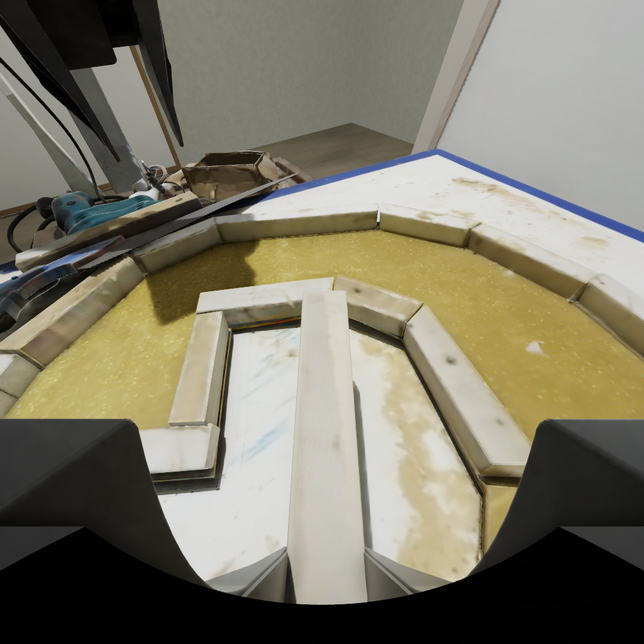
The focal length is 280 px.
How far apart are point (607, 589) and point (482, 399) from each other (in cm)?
20.0

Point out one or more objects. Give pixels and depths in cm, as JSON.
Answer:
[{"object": "hand saw", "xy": [116, 246], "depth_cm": 34.9}, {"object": "light wooden block", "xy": [319, 480], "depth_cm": 10.8}]

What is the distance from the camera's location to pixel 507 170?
3.084ft

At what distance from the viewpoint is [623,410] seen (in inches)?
7.86

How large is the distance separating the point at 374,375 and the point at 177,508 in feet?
0.552

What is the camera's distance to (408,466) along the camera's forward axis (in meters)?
0.194

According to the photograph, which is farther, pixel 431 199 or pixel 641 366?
pixel 431 199

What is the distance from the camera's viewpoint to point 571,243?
1.164ft

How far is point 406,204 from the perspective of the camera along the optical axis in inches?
17.13

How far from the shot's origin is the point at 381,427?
212 millimetres

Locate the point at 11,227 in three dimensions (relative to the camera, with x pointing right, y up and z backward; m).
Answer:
(-0.579, 0.175, -0.523)

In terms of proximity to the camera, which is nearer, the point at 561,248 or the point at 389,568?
the point at 389,568

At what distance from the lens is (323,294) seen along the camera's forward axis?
17.0 cm

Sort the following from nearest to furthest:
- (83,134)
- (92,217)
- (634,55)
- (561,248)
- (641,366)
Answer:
(641,366)
(561,248)
(92,217)
(83,134)
(634,55)

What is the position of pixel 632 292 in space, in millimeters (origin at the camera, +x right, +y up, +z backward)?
(264, 25, -239)

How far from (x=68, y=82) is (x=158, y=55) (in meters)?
0.065

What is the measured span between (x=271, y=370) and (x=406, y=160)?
51.4 cm

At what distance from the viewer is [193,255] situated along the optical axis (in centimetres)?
36.2
